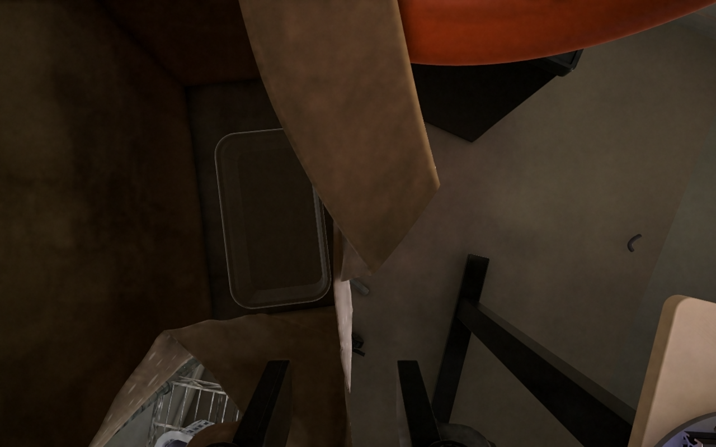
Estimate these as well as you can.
Estimate the depth separation of the spot at (609,382) relative to the wire rack at (160,392). Answer in cm. Answer in JSON. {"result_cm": 69}
Estimate the depth separation of the spot at (488,204) relative to the spot at (225,313). Answer in cm. Answer in JSON. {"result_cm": 100}
From the camera's point of view, is the spot at (456,222) more than 65 centimetres away? Answer in JSON. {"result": true}
